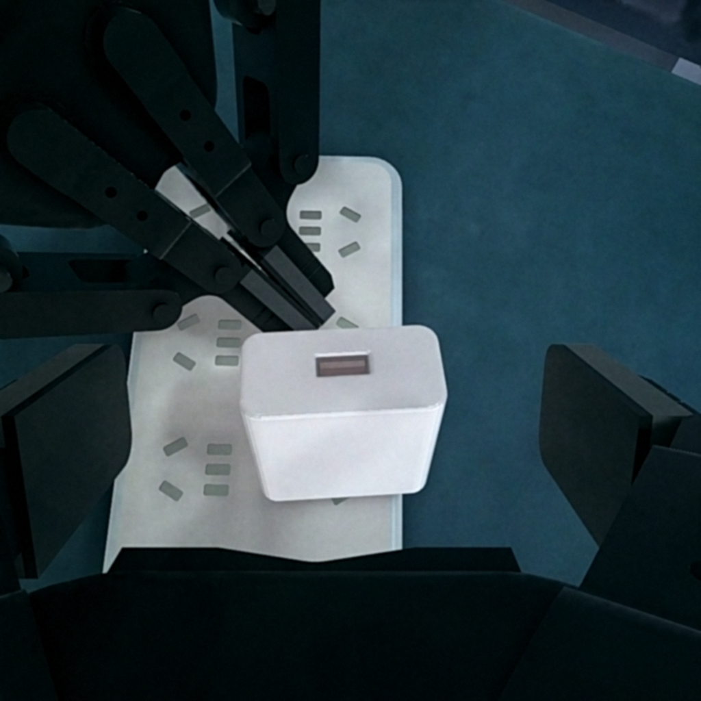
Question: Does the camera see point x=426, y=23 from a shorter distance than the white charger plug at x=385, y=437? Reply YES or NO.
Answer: NO

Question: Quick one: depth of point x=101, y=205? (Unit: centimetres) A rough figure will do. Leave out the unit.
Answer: 14

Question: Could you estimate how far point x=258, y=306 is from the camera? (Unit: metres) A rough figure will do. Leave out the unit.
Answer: 0.19

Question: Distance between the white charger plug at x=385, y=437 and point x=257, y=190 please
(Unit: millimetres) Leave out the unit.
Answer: 72

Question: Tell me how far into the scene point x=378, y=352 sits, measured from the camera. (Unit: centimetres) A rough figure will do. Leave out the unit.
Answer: 16

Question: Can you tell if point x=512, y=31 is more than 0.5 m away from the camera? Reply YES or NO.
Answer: NO

